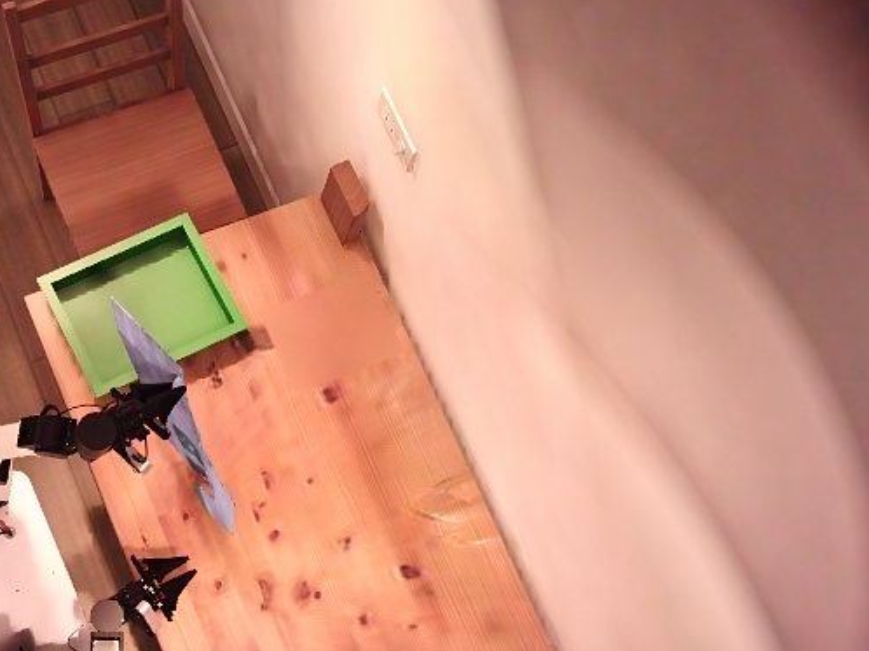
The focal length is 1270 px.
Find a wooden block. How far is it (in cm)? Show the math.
Pixel: (348, 191)
Edges: (329, 169), (359, 231)
Apparent size = √((359 - 329)² + (231 - 169)²) = 69 px
Physical size ≈ 15.7 cm
Depth = focal length × physical size / apparent size = 1270 × 15.7 / 69 = 289.0 cm
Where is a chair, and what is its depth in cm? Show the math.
Pixel: (157, 177)
Edges: (29, 133), (195, 98)
Apparent size = √((195 - 29)² + (133 - 98)²) = 170 px
Physical size ≈ 42.8 cm
Depth = focal length × physical size / apparent size = 1270 × 42.8 / 170 = 319.7 cm
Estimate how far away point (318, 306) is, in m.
2.804
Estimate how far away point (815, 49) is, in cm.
125.0
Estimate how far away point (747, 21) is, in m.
1.333
